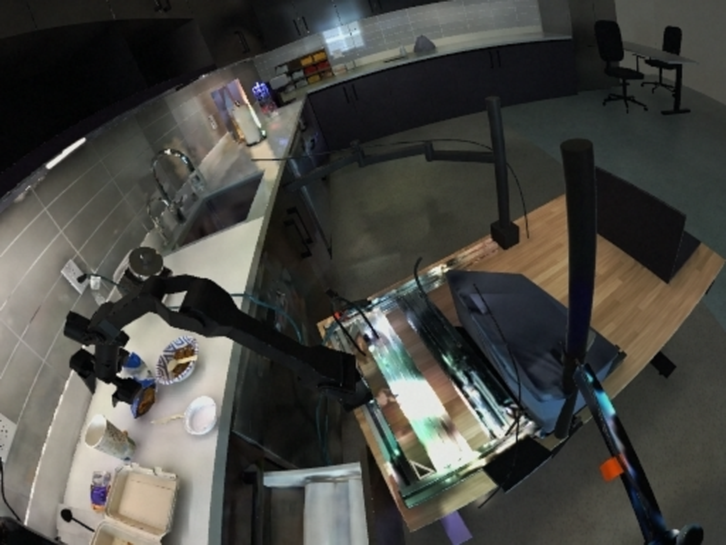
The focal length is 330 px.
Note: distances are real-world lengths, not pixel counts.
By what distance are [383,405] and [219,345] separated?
0.437 m

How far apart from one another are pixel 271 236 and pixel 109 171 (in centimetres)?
81.1

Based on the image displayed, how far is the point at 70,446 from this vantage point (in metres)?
0.617

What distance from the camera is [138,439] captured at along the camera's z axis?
62.2 centimetres

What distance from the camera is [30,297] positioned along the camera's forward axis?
0.649 metres

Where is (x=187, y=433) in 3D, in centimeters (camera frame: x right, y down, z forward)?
(-38.7, 35.6, 60.8)

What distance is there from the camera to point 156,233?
4.465 ft

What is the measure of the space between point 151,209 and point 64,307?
724 millimetres

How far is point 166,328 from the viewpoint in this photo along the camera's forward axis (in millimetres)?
910

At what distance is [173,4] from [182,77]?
0.549 m

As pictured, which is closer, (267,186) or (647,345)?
(647,345)

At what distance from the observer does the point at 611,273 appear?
717 millimetres

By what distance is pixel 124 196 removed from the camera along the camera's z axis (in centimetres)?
118.7

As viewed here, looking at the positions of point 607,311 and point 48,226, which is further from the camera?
point 48,226

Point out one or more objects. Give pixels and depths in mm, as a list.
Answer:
- beige clamshell takeout container [155, 497]: 490 mm
- white patterned paper cup [116, 443]: 544 mm
- patterned paper bowl [177, 344]: 792 mm
- small white round dish [199, 410]: 644 mm

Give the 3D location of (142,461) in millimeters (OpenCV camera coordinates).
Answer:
(-515, 442, 571)

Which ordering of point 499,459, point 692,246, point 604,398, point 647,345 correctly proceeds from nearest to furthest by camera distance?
point 604,398 < point 499,459 < point 647,345 < point 692,246

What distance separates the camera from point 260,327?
1.718 ft
